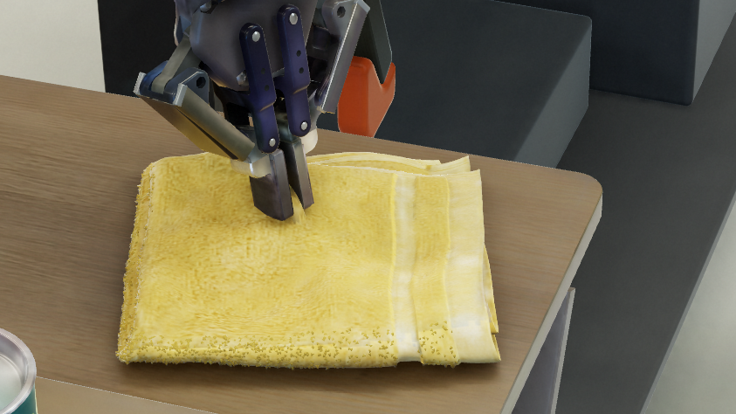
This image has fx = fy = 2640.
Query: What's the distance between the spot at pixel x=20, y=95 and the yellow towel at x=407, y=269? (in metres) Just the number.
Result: 0.29
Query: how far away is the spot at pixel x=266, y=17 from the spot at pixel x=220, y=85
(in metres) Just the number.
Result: 0.04
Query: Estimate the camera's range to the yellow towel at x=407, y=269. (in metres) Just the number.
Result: 1.28
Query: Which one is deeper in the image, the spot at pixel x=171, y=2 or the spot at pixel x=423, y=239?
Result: spot at pixel x=171, y=2
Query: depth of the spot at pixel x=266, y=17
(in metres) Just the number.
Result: 1.26
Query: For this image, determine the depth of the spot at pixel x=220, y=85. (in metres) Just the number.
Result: 1.27
